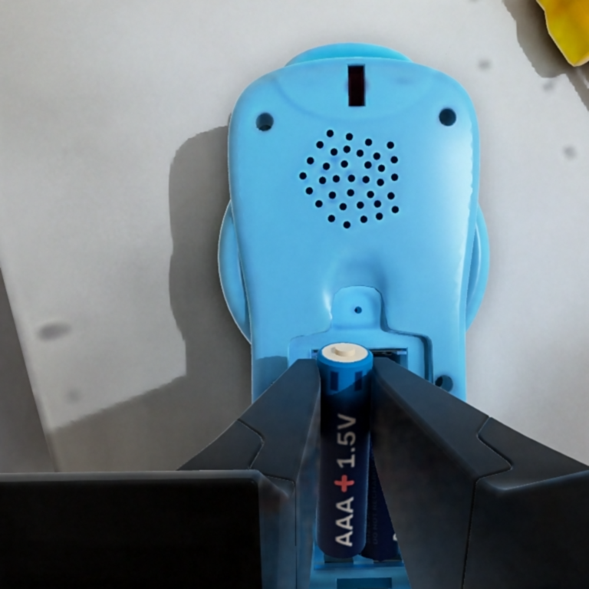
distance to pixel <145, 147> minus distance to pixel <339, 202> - 31 millimeters
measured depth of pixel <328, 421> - 103 millimeters
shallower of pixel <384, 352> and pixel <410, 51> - pixel <384, 352>
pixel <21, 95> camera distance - 157 millimeters
